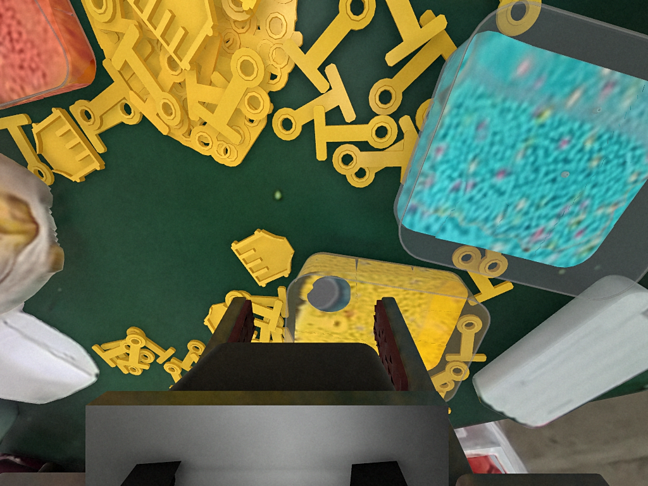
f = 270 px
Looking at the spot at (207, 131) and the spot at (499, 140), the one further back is the spot at (207, 131).
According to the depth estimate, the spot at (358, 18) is 15.2 centimetres from the camera.
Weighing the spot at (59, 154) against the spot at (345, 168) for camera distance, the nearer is the spot at (345, 168).
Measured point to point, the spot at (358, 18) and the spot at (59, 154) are 24.5 centimetres apart.
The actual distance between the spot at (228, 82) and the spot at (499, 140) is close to 16.7 centimetres.
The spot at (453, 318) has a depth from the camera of 22.3 centimetres.
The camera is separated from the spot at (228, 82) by 17.2 centimetres.
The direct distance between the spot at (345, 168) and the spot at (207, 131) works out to 9.9 centimetres.
